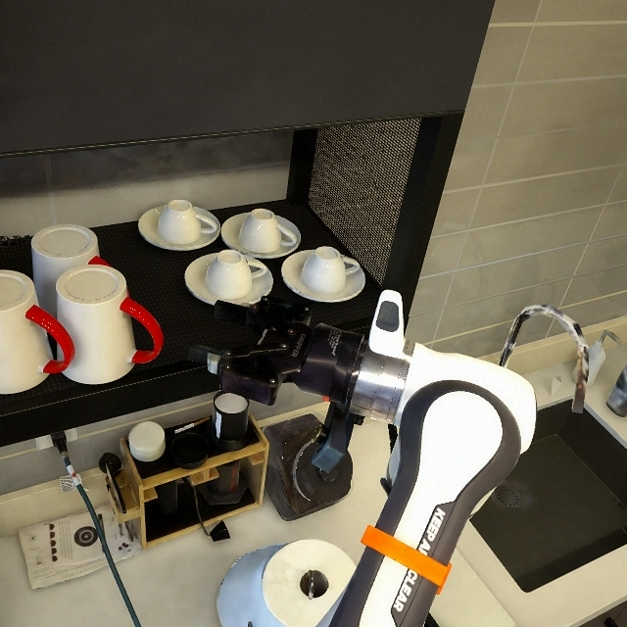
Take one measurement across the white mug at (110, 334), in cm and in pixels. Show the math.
Real size: about 13.0 cm
Edge pixels: (104, 265), (115, 380)
Size in the image = sqrt((115 - 104)^2 + (380 - 265)^2) = 116 px
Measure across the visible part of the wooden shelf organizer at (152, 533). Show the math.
Real size: about 30.8 cm
Edge pixels: (110, 501), (269, 444)
Size in the image = sqrt((269 - 110)^2 + (501 - 444)^2) = 169 px
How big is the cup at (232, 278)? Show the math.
Real size: about 6.1 cm
Edge pixels: (223, 298), (243, 256)
Size in the image = sqrt((243 - 223)^2 + (298 - 256)^2) = 47 px
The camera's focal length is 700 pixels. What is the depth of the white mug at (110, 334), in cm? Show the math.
Distance from the camera = focal length * real size / size in the image = 700 * 13.0 / 116 = 78.4 cm
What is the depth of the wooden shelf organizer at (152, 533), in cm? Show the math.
Distance from the camera = focal length * real size / size in the image = 700 * 30.8 / 169 = 127.6 cm
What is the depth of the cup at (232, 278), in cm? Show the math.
Distance from the camera = focal length * real size / size in the image = 700 * 6.1 / 47 = 90.9 cm
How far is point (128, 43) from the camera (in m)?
0.56
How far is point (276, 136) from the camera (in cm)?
108.7
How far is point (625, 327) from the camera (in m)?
2.01
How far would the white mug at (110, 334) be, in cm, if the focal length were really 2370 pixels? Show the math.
Distance from the camera = focal length * real size / size in the image = 2370 * 13.0 / 116 = 265.6 cm
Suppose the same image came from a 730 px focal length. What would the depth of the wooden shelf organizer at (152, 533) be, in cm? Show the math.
Distance from the camera = focal length * real size / size in the image = 730 * 30.8 / 169 = 133.0 cm
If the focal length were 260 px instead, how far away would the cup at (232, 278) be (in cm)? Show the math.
Distance from the camera = focal length * real size / size in the image = 260 * 6.1 / 47 = 33.7 cm
